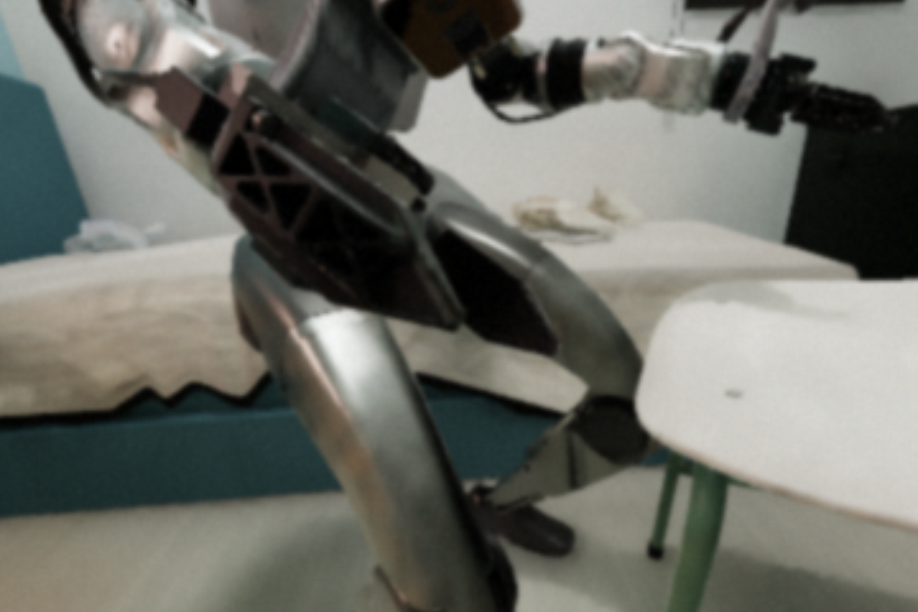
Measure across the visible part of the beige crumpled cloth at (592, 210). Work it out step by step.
Physical size ≈ 34.1 cm
Edges: (513, 210), (640, 210)
Apparent size = 640 − 513 = 127 px
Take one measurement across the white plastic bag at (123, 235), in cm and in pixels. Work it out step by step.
Physical size ≈ 23.4 cm
Edges: (76, 235), (157, 235)
Apparent size = 157 − 76 = 81 px
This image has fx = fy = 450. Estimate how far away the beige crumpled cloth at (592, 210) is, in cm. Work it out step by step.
Depth = focal length × physical size / apparent size = 450 × 34.1 / 127 = 120.8 cm
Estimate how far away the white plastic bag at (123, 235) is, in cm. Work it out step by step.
Depth = focal length × physical size / apparent size = 450 × 23.4 / 81 = 130.0 cm
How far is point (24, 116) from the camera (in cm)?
131.6
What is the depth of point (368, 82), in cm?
17.5
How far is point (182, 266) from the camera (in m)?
0.792
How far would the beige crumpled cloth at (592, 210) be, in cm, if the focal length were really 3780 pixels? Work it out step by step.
Depth = focal length × physical size / apparent size = 3780 × 34.1 / 127 = 1014.9 cm
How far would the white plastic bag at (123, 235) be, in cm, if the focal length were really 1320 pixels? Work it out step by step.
Depth = focal length × physical size / apparent size = 1320 × 23.4 / 81 = 381.3 cm
